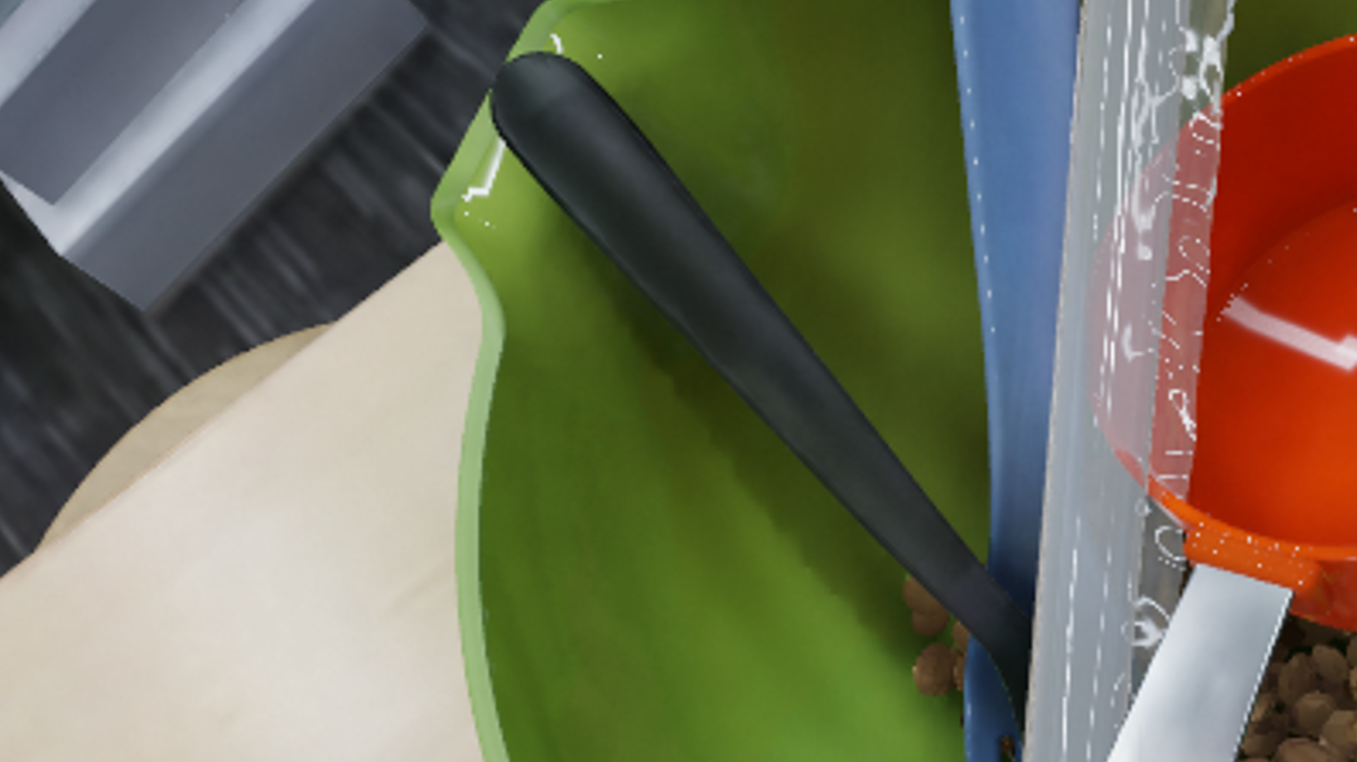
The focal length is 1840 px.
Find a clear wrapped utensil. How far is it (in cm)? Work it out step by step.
Position in the image: (1150, 104)
Endpoints: (1059, 270), (1206, 284)
Span in pixels = sqrt((1206 - 1059)^2 + (284 - 270)^2) = 148 px
Physical span ≈ 1.8 cm
Distance from the camera = focal length * physical span / span in pixels = 1840 * 1.8 / 148 = 22.4 cm
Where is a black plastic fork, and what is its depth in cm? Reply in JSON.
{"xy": [736, 343], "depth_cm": 23.7}
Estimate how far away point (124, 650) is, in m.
0.338
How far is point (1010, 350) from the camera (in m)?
0.235
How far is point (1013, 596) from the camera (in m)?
0.250
